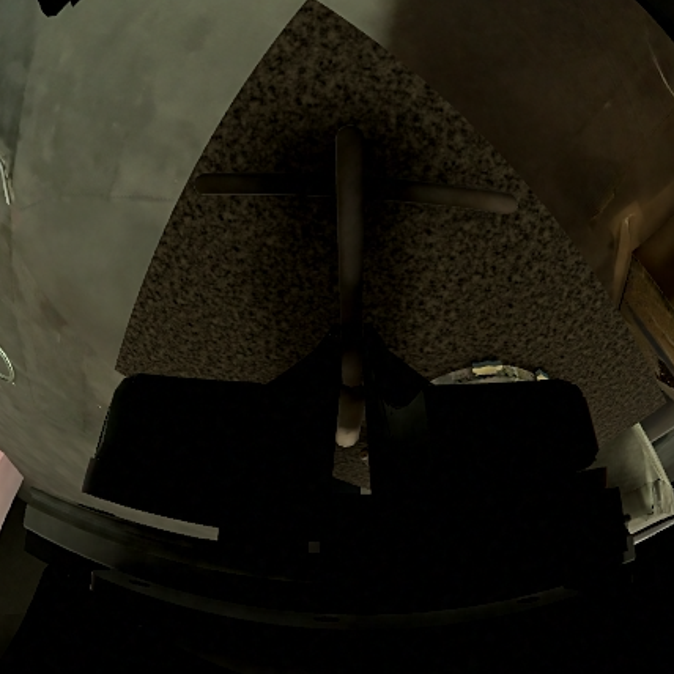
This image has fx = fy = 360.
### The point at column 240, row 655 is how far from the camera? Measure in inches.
0.8 inches

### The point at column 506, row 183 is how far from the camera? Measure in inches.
5.1 inches

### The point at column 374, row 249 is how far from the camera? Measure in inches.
6.2 inches

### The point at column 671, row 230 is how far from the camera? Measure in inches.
11.2 inches

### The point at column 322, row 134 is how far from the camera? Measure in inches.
4.9 inches

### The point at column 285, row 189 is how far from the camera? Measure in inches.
4.3 inches

